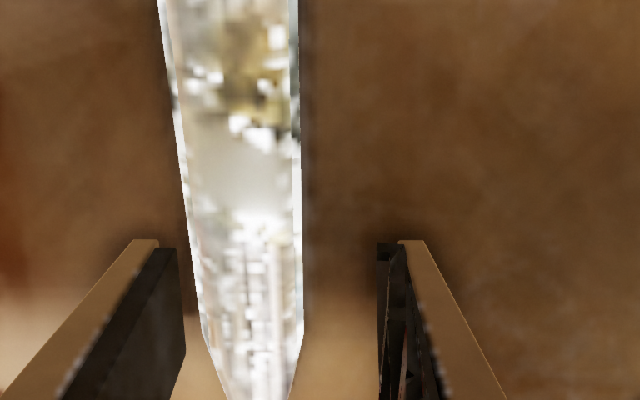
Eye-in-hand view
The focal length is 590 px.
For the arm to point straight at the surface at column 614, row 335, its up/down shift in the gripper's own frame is 0.5 in down.
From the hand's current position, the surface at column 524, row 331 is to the right.
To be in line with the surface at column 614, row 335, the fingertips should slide 2.3 in right.
